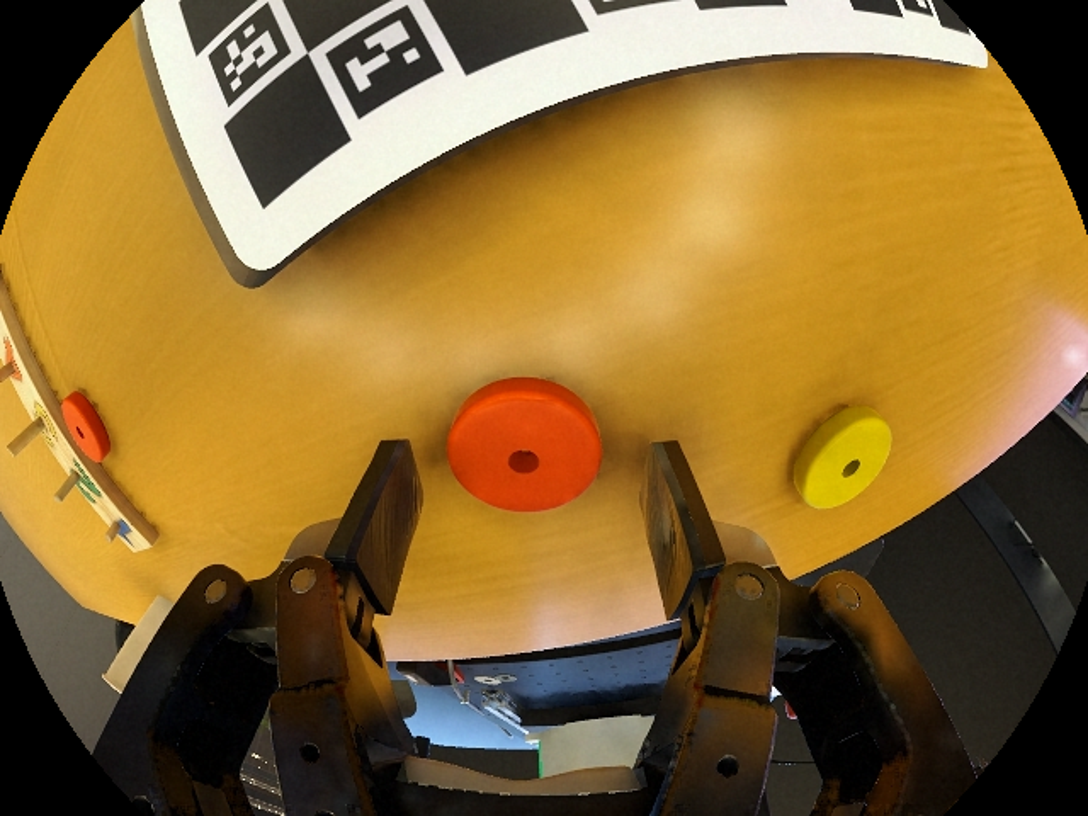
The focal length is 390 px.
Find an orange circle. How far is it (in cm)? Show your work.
Pixel: (515, 432)
Edge pixels: (447, 444), (601, 444)
Span in pixels = 601 - 447 = 154 px
True span ≈ 3.6 cm
Distance = focal length · true span / span in pixels = 390 · 3.6 / 154 = 9.1 cm
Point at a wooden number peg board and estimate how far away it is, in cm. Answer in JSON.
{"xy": [133, 527], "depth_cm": 12.6}
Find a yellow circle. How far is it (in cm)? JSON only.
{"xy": [820, 481], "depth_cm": 10.0}
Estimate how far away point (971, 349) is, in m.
0.083
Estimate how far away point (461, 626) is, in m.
0.163
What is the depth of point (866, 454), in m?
0.095
